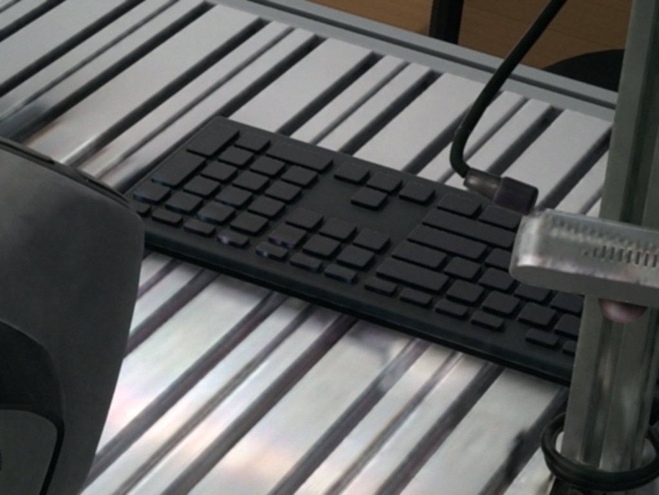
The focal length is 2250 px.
(1) Is the spot at (176,107) further away from the camera than the spot at (288,422)?
(A) Yes (B) No
Solution: (A)
(2) what is distance of the spot at (104,388) to the camera
(A) 65.7 centimeters (B) 94.3 centimeters (C) 45.8 centimeters (D) 31.9 centimeters
Solution: (A)
(3) Which object lies further away from the lens, the spot at (513,395) or the spot at (147,101)?
(A) the spot at (513,395) (B) the spot at (147,101)
Solution: (B)
(4) Report the depth value at the spot at (395,231).
(A) 458.0 centimeters (B) 117.9 centimeters (C) 232.4 centimeters
Solution: (B)
(5) Tell me the distance between the spot at (104,388) and the spot at (511,439).
(A) 43.3 centimeters (B) 74.0 centimeters (C) 126.6 centimeters
Solution: (A)
(6) How far into the scene is the spot at (511,439), counting from the camera?
(A) 50.9 centimeters (B) 11.7 centimeters (C) 105.9 centimeters (D) 24.4 centimeters
Solution: (C)
